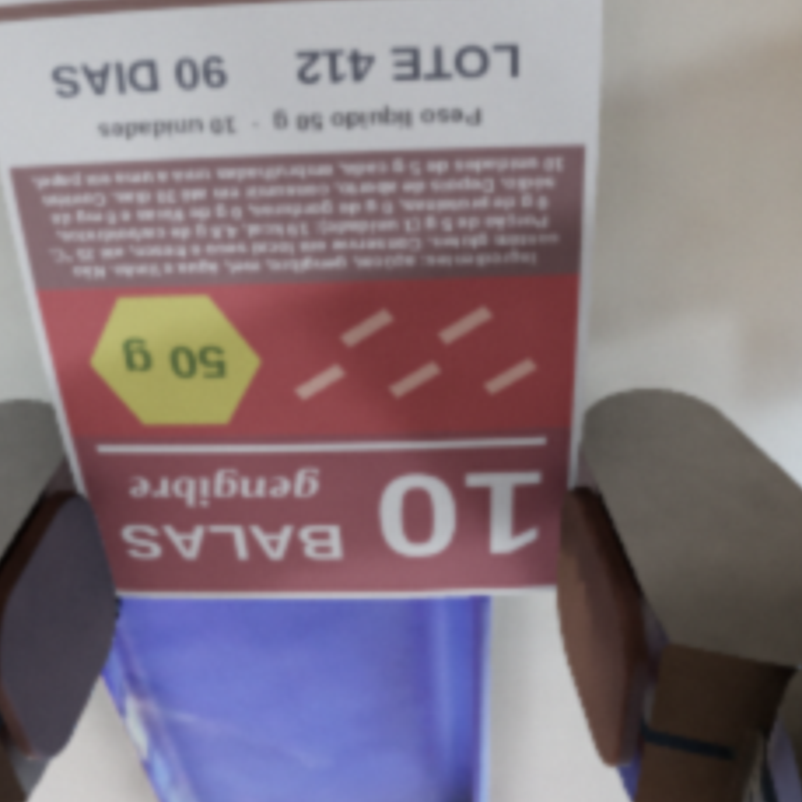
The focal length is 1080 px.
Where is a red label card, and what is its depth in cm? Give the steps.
Pixel: (327, 152)
Edge pixels: (21, 267), (591, 267)
Span in the image = 591 - 21 = 570 px
Physical span ≈ 6.7 cm
Depth = focal length × physical span / span in the image = 1080 × 6.7 / 570 = 12.7 cm
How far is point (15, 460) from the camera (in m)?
0.134
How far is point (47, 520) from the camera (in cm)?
12.6
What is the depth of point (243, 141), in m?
0.115
